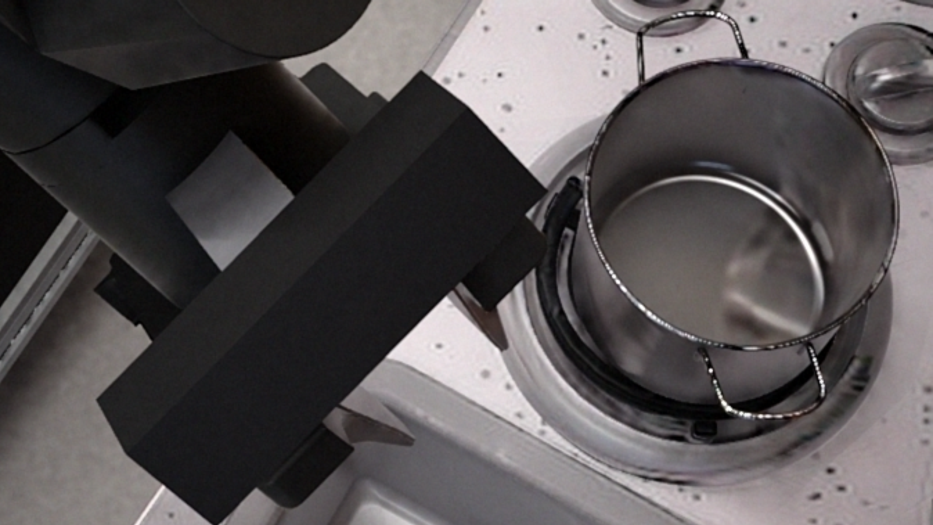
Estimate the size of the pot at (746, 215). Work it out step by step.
Physical size ≈ 10.6 cm
Edge pixels: (665, 395), (794, 69)
Size in the image = √((794 - 665)² + (395 - 69)²) = 351 px
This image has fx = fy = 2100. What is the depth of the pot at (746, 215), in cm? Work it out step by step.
Distance from the camera = focal length · physical size / size in the image = 2100 · 10.6 / 351 = 63.4 cm
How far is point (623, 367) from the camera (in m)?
0.649
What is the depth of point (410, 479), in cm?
71.5
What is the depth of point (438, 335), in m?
0.684
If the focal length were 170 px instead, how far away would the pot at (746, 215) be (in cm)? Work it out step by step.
Distance from the camera = focal length · physical size / size in the image = 170 · 10.6 / 351 = 5.1 cm
